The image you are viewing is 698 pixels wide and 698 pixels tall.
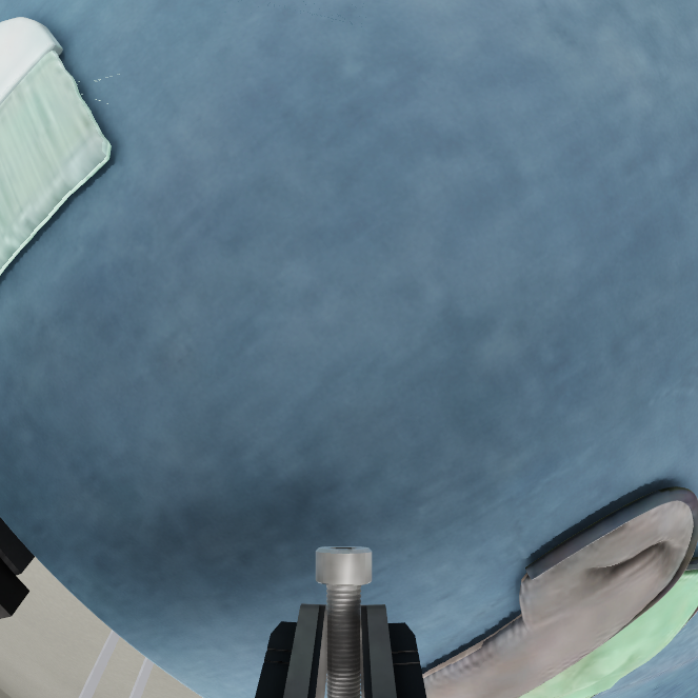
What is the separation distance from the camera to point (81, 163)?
125 millimetres

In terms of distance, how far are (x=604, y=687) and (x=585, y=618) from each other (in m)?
0.14

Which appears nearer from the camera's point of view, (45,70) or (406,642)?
(406,642)

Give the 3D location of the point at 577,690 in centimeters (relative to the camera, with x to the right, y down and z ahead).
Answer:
(16.8, 24.6, 20.2)

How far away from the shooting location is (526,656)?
17.5cm

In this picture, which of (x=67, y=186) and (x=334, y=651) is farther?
(x=67, y=186)

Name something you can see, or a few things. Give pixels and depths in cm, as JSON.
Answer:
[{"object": "small silver rod", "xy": [344, 644], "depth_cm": 9.4}]

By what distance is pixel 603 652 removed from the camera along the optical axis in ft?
0.64

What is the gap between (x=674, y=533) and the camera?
162 mm

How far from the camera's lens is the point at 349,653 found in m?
0.09

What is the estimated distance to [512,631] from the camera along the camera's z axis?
18.3 centimetres

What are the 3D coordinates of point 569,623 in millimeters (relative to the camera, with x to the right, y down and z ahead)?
(119, 146, 170)

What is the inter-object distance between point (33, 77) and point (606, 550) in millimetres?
337

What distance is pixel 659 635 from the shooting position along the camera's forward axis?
0.19 m

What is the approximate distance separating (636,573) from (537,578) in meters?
0.06

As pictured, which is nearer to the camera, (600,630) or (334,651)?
(334,651)

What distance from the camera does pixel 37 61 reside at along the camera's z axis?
0.11m

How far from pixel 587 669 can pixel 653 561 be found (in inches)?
4.56
